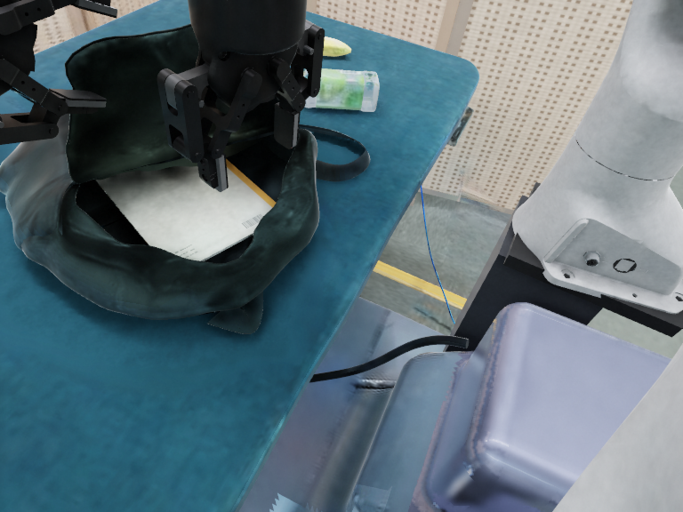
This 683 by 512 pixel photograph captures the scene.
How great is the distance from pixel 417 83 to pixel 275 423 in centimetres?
69.2

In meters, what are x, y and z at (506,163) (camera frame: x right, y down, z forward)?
(0.556, -0.313, 1.523)

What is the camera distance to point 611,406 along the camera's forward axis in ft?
1.386

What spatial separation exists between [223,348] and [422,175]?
392 millimetres

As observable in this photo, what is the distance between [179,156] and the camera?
0.521 meters

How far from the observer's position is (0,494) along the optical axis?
35.3cm

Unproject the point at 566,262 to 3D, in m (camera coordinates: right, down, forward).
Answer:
(0.271, 0.008, 0.546)

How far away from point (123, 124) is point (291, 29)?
24.3cm

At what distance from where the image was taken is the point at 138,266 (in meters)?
0.443

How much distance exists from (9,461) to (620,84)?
0.634m

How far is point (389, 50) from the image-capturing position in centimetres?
94.4

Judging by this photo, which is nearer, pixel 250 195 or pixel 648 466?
pixel 648 466

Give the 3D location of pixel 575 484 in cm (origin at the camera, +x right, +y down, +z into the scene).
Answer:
(6.5, 6.4, 12.6)

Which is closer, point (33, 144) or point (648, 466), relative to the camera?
point (648, 466)

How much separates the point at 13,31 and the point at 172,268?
228 millimetres

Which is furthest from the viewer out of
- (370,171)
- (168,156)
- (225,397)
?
(370,171)

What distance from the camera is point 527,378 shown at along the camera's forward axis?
0.433m

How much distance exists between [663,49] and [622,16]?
0.947 meters

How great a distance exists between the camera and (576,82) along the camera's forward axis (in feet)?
4.229

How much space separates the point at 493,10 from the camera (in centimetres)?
119.8

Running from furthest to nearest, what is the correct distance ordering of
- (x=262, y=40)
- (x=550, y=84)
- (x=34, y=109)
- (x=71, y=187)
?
(x=550, y=84) → (x=71, y=187) → (x=34, y=109) → (x=262, y=40)

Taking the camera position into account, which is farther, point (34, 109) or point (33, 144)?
point (33, 144)

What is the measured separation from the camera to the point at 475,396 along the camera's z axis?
1.483ft
